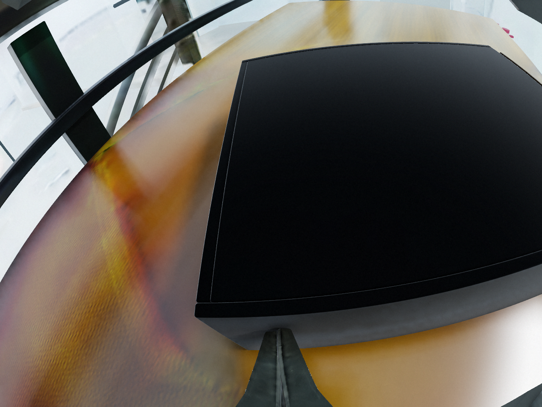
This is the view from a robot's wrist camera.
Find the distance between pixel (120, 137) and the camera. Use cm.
32.5 cm.
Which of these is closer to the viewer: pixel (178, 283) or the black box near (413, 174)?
The black box near (413, 174).
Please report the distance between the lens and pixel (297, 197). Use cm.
10.8 cm.
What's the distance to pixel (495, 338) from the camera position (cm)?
10.4 cm.
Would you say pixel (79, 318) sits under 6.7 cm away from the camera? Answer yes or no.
No.
